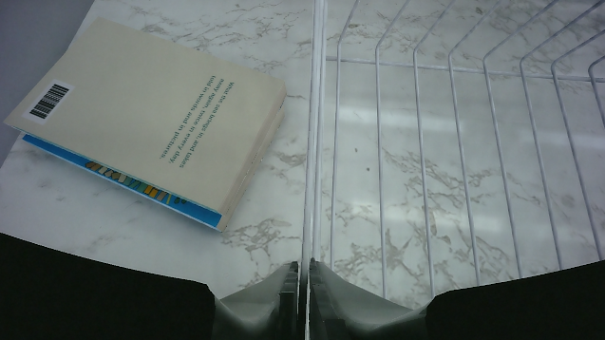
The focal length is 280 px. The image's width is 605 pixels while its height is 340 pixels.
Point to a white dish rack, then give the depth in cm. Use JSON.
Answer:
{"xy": [317, 11], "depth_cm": 11.6}

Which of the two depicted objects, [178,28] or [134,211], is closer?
[134,211]

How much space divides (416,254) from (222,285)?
0.167m

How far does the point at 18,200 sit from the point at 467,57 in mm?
480

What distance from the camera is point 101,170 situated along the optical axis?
0.243 m

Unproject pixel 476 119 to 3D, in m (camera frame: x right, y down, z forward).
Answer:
(0.183, -0.053, 0.297)

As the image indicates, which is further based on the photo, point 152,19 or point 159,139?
point 152,19

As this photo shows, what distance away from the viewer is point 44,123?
236 millimetres

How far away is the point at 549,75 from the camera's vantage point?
22.9 centimetres

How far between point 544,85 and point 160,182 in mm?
406

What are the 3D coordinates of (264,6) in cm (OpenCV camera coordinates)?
(-4.7, -20.3, 35.0)

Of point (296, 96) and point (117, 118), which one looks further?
point (296, 96)

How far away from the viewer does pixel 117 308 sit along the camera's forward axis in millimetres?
22

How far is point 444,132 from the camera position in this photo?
11.42 inches

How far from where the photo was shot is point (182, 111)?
9.54 inches

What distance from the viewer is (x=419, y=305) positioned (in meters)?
0.231

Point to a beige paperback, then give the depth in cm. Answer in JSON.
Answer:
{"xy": [159, 141], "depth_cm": 23.2}

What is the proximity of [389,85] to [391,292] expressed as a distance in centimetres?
20.9

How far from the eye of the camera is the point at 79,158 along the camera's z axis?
0.810 feet
